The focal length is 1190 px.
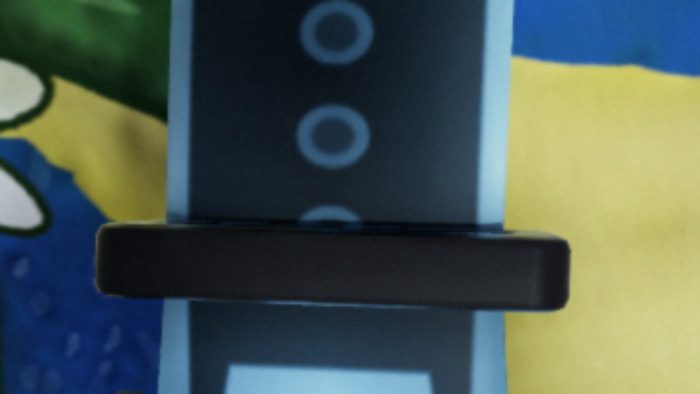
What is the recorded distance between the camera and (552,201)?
0.15 metres

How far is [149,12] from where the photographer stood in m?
0.14

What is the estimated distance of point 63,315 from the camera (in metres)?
0.15

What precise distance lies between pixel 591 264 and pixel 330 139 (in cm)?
8.9

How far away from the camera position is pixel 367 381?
7.3 cm

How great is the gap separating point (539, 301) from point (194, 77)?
24 mm

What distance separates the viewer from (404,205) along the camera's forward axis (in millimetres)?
71

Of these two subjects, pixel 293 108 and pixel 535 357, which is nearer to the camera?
pixel 293 108

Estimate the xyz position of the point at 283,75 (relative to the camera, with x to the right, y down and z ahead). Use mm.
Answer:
(-4, -7, 71)

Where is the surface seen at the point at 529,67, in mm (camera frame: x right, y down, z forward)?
(21, -15, 140)

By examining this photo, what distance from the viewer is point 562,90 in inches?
5.58

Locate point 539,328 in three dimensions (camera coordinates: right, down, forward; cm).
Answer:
(2.5, 1.7, 15.7)

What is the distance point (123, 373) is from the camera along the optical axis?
0.16m

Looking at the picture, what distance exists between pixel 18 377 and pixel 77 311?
0.047ft

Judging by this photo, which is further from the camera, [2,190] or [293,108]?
[2,190]

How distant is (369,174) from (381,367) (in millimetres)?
12

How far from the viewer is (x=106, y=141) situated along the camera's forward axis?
14.3 centimetres

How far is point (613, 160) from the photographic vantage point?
146 mm

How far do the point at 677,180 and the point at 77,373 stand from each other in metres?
0.08

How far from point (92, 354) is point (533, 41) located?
0.232ft

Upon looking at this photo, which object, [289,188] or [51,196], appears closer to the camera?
[289,188]
